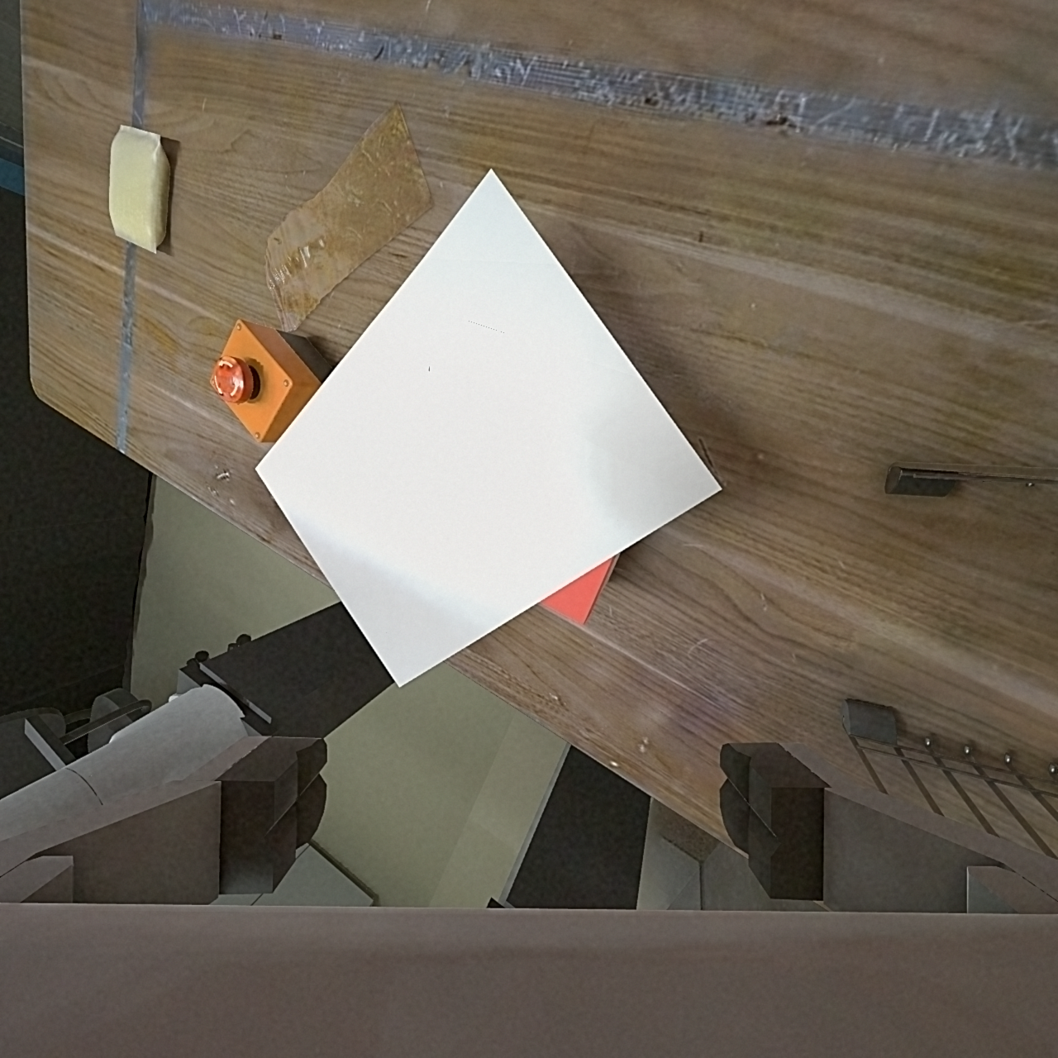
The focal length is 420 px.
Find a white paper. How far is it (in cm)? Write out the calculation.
Position in the image: (493, 555)
Opposite edges: (370, 324), (560, 588)
Size in pixels = sqrt((560 - 370)**2 + (588 - 324)**2) = 325 px
Actual size ~ 21.6 cm
Depth = focal length * actual size / size in pixels = 420 * 21.6 / 325 = 27.9 cm
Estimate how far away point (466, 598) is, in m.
0.292
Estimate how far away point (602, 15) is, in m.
0.269
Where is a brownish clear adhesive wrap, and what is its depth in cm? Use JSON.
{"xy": [374, 208], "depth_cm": 35.2}
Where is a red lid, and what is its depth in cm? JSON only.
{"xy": [573, 598], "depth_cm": 26.5}
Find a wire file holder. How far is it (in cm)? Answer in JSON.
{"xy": [868, 726], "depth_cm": 27.3}
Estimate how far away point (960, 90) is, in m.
0.218
